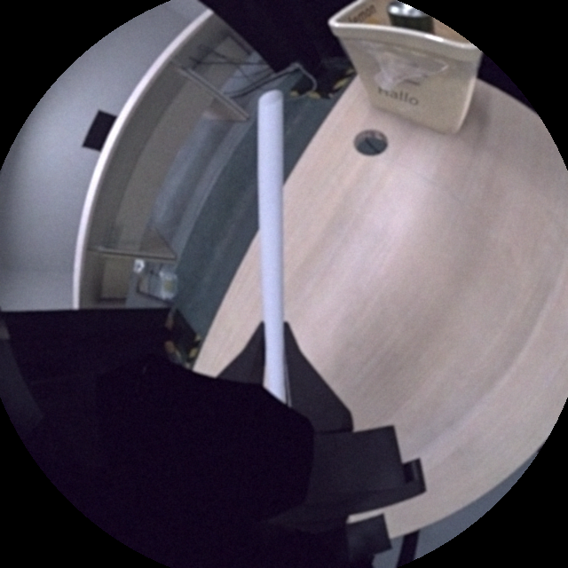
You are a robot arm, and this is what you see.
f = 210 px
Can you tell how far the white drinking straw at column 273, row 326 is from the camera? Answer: Maybe 119 mm.
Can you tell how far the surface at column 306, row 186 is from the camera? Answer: Maybe 272 mm.
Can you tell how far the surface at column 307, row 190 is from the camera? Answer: Maybe 272 mm.
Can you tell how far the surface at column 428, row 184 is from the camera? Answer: Maybe 192 mm.
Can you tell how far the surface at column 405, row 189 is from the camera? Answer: Maybe 207 mm.
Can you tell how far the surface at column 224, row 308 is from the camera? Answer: Maybe 347 mm.
